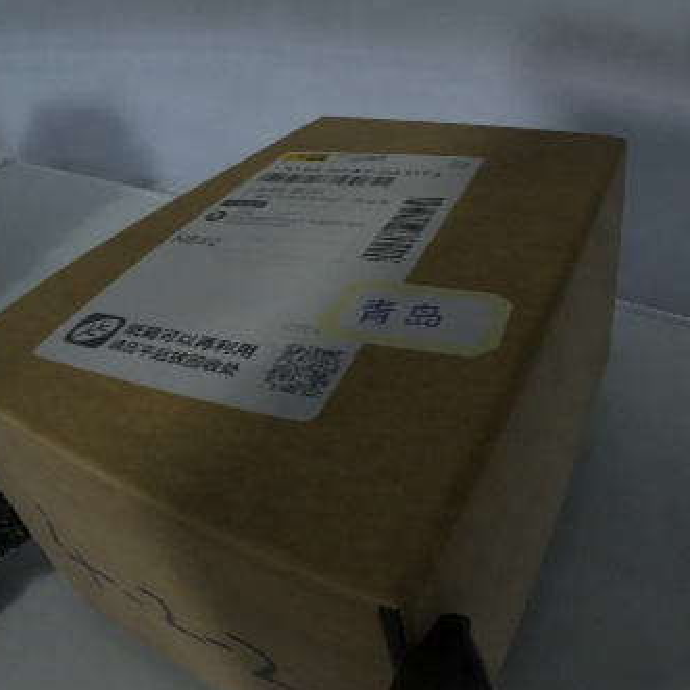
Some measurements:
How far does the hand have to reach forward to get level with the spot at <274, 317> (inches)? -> 2 inches
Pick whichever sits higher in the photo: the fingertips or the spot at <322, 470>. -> The spot at <322, 470>
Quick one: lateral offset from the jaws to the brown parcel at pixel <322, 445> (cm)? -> Left 2 centimetres
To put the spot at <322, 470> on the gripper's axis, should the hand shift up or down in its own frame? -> Up
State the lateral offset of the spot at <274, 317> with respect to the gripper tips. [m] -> Left 0.04 metres
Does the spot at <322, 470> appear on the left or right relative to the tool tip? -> Left
